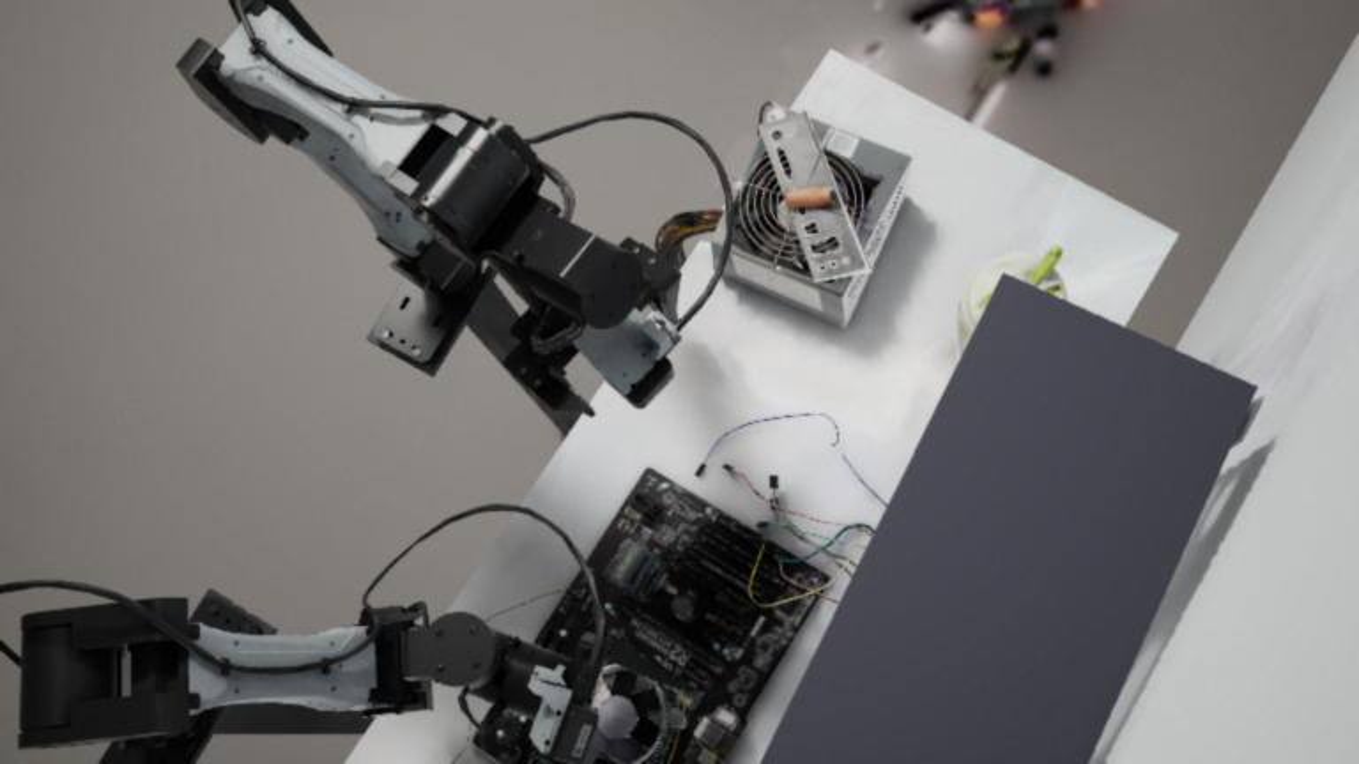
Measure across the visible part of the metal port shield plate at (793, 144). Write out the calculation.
Physical size ≈ 16.7 cm
Edge pixels: (785, 118), (843, 277)
Size in pixels = sqrt((843 - 785)^2 + (277 - 118)^2) = 169 px
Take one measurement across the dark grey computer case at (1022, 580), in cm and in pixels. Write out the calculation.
Physical size ≈ 17.6 cm
Edge pixels: (884, 512), (1142, 640)
Size in pixels = sqrt((1142 - 884)^2 + (640 - 512)^2) = 288 px
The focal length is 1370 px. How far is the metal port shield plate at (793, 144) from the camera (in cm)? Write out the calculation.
Distance = focal length * physical size / size in pixels = 1370 * 16.7 / 169 = 135.4 cm
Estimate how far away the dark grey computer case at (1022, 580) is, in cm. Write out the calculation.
Distance = focal length * physical size / size in pixels = 1370 * 17.6 / 288 = 83.7 cm
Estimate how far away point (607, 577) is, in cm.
130.4
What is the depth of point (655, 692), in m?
1.238
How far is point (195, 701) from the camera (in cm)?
94.5
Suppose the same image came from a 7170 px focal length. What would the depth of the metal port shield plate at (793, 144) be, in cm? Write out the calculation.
Distance = focal length * physical size / size in pixels = 7170 * 16.7 / 169 = 708.5 cm
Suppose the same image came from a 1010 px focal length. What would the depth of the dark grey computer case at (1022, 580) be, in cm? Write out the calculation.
Distance = focal length * physical size / size in pixels = 1010 * 17.6 / 288 = 61.7 cm
